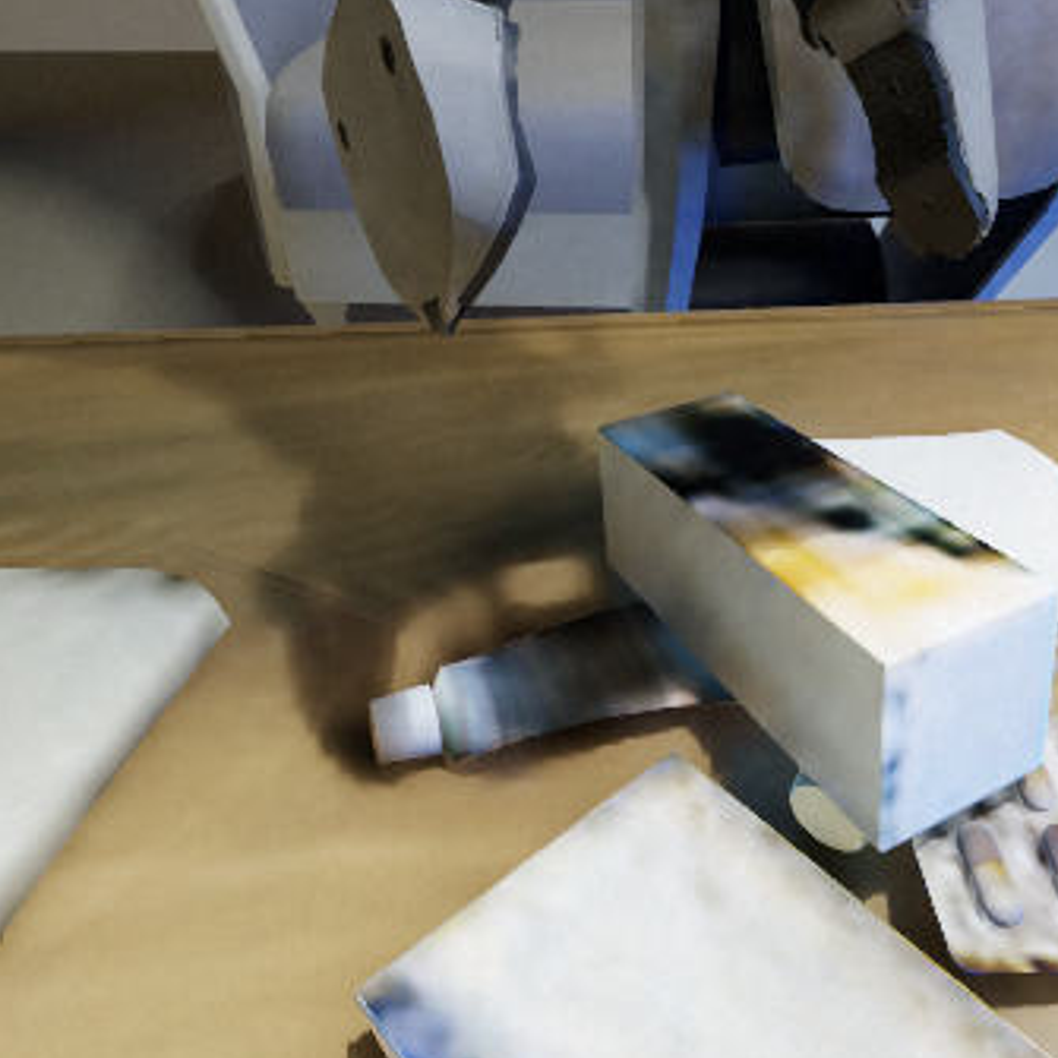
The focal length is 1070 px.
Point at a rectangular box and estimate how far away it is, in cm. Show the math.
Pixel: (772, 544)
Edges: (723, 688), (918, 505)
Span in pixels = √((918 − 723)² + (688 − 505)²) = 267 px
Actual span ≈ 5.8 cm
Distance = focal length × actual span ÷ span in pixels = 1070 × 5.8 ÷ 267 = 23.2 cm
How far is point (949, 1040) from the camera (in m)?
0.17
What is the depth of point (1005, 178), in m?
0.46
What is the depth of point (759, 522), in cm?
22.2
